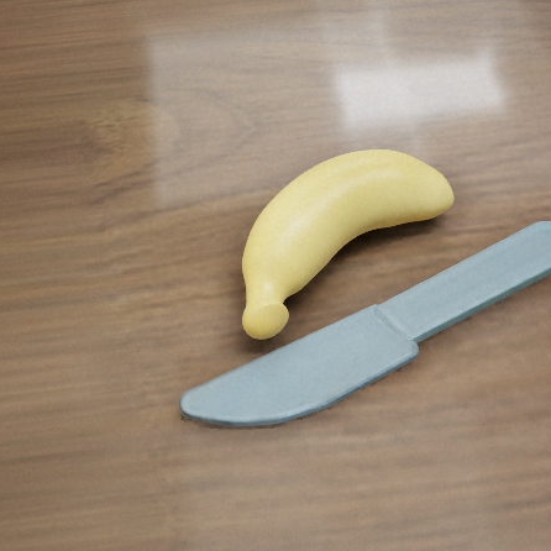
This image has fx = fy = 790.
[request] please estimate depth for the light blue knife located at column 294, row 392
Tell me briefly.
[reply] Close to 17 cm.
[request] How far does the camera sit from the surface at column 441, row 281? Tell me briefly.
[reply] The camera is 19 cm from the surface at column 441, row 281.
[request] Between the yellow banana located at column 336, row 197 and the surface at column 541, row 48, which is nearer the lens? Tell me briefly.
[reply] The yellow banana located at column 336, row 197 is closest.
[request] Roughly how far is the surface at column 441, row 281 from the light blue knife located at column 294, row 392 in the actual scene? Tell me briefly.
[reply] Straight line: 5 cm.
